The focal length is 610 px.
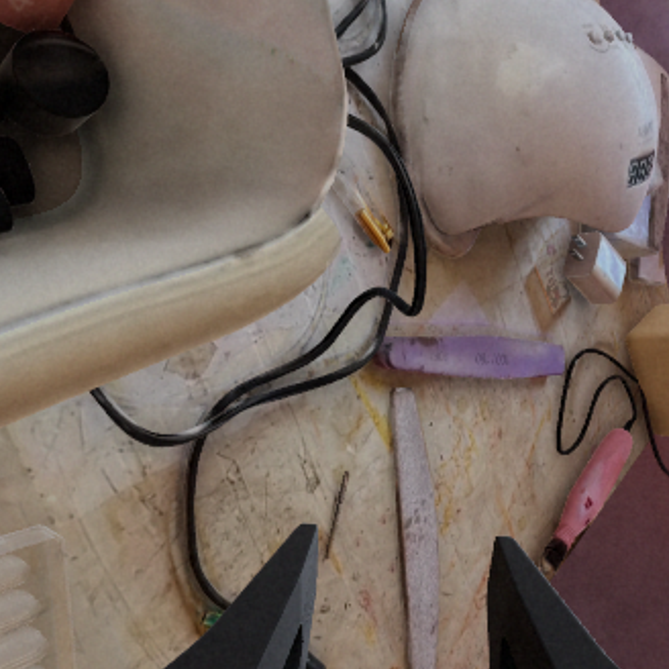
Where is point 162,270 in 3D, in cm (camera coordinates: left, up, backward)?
(3.3, 1.3, -12.2)

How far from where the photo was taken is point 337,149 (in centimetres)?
14.6

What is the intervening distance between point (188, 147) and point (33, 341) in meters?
0.111

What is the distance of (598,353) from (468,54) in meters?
0.270

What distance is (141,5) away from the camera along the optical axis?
0.195 metres

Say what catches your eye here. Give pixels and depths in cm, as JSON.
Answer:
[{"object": "purple nail file", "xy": [506, 362], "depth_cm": 37.9}, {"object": "grey nail file", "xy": [423, 655], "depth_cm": 33.8}, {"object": "pink electric nail drill", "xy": [586, 494], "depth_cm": 42.6}, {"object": "white uv nail lamp", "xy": [492, 113], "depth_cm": 31.2}]

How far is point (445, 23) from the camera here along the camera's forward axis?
0.326m

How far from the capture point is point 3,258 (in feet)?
0.604

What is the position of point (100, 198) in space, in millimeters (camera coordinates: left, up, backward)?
(84, 51, -233)

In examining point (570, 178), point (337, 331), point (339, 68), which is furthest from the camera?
point (570, 178)

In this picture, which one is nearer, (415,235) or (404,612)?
(415,235)

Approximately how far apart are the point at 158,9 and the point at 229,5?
0.110 ft

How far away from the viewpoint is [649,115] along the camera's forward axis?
0.331 m

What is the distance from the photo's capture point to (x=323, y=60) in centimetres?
15.1

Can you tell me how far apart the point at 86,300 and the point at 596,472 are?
0.417 metres

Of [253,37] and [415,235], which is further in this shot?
[415,235]

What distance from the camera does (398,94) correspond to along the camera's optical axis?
34.0cm

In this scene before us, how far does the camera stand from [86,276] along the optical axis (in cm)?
13.0
